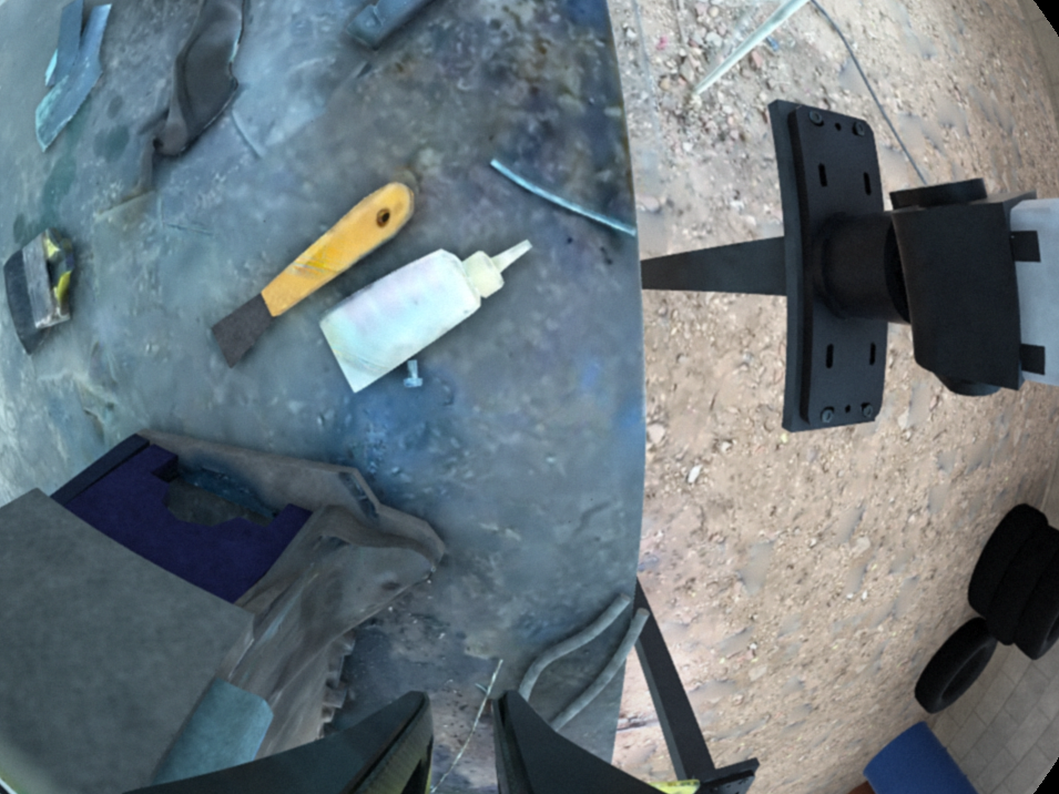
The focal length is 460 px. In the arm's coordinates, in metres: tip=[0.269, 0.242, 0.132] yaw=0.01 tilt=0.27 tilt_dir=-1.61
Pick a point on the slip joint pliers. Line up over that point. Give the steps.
Slip joint pliers: at (525, 690)
Where the gripper would land: (489, 458)
Gap right in the picture ≈ 0.026 m
Gap up in the picture ≈ -0.189 m
Picture right, in the arm's axes = (cos(yaw), sin(yaw)) = (cos(0.01), sin(0.01)) = (1.000, 0.010)
Picture up, in the arm's axes = (-sin(yaw), cos(yaw)) = (-0.010, 1.000)
Move = gap right × picture right + gap up × picture up = 0.026 × (1.000, 0.010) + (-0.189) × (-0.010, 1.000) = (0.028, -0.189) m
Target = tip + move = (0.269, 0.242) + (0.028, -0.189) = (0.297, 0.053) m
Distance to move = √(0.028² + (-0.189)²) = 0.191 m
Lined up before moving (within 0.02 m)? 0.191 ≥ 0.02, so no
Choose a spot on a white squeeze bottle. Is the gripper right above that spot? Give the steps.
White squeeze bottle: at (430, 306)
Where the gripper would land: (489, 458)
Gap right in the picture ≈ -0.028 m
Gap up in the picture ≈ 0.087 m
Picture right, in the arm's axes = (cos(yaw), sin(yaw)) = (cos(0.01), sin(0.01)) = (1.000, 0.010)
Picture up, in the arm's axes = (-sin(yaw), cos(yaw)) = (-0.010, 1.000)
Move = gap right × picture right + gap up × picture up = -0.028 × (1.000, 0.010) + 0.087 × (-0.010, 1.000) = (-0.029, 0.087) m
Target = tip + move = (0.269, 0.242) + (-0.029, 0.087) = (0.240, 0.329) m
Distance to move = √((-0.029)² + 0.087²) = 0.092 m
Lined up (within 0.02 m)? 0.092 ≥ 0.02, so no
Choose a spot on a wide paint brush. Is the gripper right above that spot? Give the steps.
Wide paint brush: at (37, 312)
Where the gripper would land: (489, 458)
Gap right in the picture ≈ -0.356 m
Gap up in the picture ≈ 0.108 m
Picture right, in the arm's axes = (cos(yaw), sin(yaw)) = (cos(0.01), sin(0.01)) = (1.000, 0.010)
Picture up, in the arm's axes = (-sin(yaw), cos(yaw)) = (-0.010, 1.000)
Move = gap right × picture right + gap up × picture up = -0.356 × (1.000, 0.010) + 0.108 × (-0.010, 1.000) = (-0.357, 0.104) m
Target = tip + move = (0.269, 0.242) + (-0.357, 0.104) = (-0.088, 0.346) m
Distance to move = √((-0.357)² + 0.104²) = 0.372 m
Lined up (within 0.02 m)? 0.372 ≥ 0.02, so no
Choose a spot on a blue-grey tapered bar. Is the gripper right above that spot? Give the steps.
Blue-grey tapered bar: at (383, 20)
Where the gripper would land: (489, 458)
Gap right in the picture ≈ -0.059 m
Gap up in the picture ≈ 0.256 m
Picture right, in the arm's axes = (cos(yaw), sin(yaw)) = (cos(0.01), sin(0.01)) = (1.000, 0.010)
Picture up, in the arm's axes = (-sin(yaw), cos(yaw)) = (-0.010, 1.000)
Move = gap right × picture right + gap up × picture up = -0.059 × (1.000, 0.010) + 0.256 × (-0.010, 1.000) = (-0.062, 0.255) m
Target = tip + move = (0.269, 0.242) + (-0.062, 0.255) = (0.207, 0.497) m
Distance to move = √((-0.062)² + 0.255²) = 0.262 m
Lined up (within 0.02 m)? 0.262 ≥ 0.02, so no
